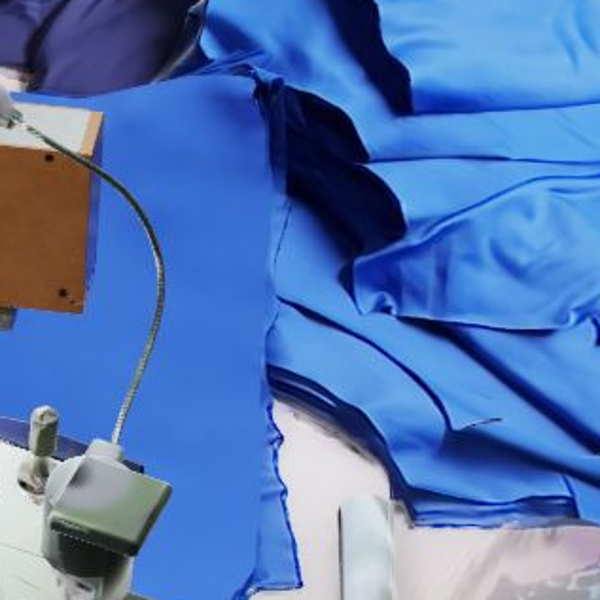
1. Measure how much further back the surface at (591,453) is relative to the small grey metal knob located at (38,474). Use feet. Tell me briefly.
Roughly 1.3 feet.
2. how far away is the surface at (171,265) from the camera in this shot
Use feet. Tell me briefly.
8.7 feet.
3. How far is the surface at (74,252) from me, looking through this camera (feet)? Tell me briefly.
Roughly 7.9 feet from the viewpoint.
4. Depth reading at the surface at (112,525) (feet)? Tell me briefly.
Roughly 7.0 feet.
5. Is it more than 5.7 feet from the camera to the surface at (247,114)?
Yes
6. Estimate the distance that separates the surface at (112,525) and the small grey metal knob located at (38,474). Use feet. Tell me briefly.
About 0.2 feet.
